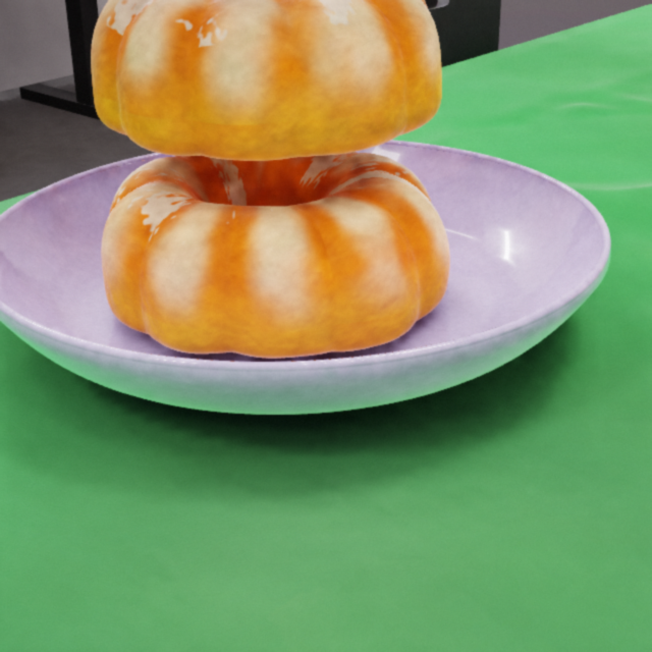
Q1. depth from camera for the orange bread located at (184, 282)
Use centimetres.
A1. Approximately 31.3 centimetres.

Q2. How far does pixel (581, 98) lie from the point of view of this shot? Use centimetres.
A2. Approximately 61.9 centimetres.

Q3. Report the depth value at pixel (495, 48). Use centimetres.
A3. Approximately 87.0 centimetres.

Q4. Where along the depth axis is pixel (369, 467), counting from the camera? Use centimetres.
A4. Approximately 28.9 centimetres.

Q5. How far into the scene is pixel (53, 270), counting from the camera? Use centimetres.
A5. Approximately 37.5 centimetres.

